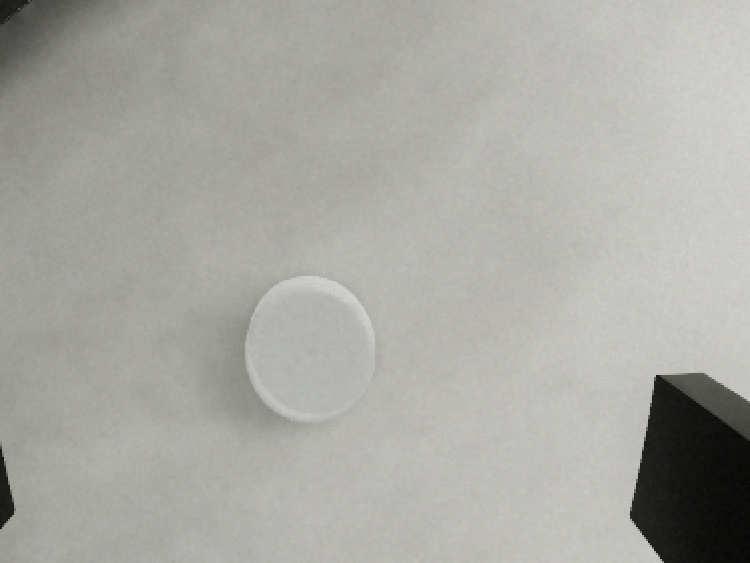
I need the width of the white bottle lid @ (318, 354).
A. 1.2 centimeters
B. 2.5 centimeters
B. 2.5 centimeters
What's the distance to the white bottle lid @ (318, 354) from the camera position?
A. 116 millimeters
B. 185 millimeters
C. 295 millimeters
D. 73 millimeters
A. 116 millimeters
